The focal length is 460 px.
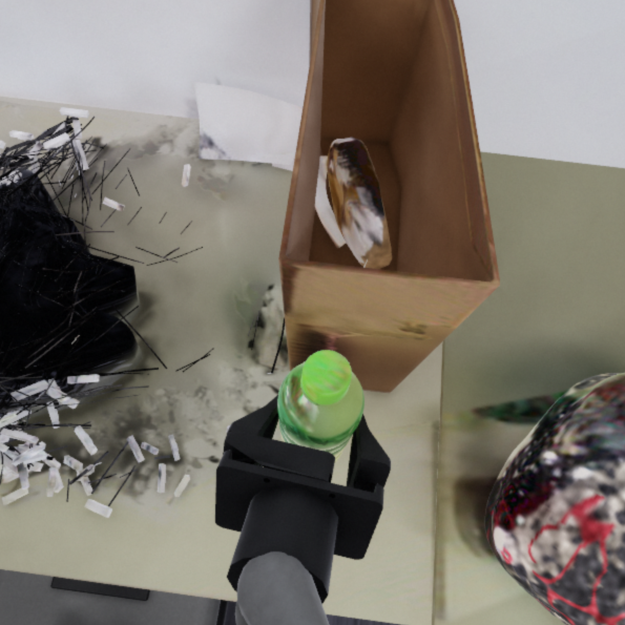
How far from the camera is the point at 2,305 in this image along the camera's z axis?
0.437 metres

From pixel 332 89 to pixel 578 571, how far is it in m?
0.577

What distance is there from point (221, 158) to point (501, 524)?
1.823 feet

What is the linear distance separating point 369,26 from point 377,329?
345 mm

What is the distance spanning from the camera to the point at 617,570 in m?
0.352

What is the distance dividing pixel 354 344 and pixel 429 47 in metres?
0.310

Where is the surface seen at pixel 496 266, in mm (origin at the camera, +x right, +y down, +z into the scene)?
(122, -30, 305)

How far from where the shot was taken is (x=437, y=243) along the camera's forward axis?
1.372 ft

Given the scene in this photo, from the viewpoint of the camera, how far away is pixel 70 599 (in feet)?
2.956

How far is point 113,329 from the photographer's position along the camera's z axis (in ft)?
1.542

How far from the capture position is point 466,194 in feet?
1.175

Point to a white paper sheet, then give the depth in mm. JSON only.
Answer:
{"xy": [242, 131], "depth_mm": 638}

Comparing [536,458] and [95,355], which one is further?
[95,355]

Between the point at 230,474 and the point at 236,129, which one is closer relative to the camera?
the point at 230,474

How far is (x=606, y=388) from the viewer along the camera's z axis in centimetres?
43.3

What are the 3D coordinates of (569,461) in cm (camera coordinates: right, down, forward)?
(23.0, 13.3, 39.8)

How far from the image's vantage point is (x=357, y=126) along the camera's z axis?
648mm
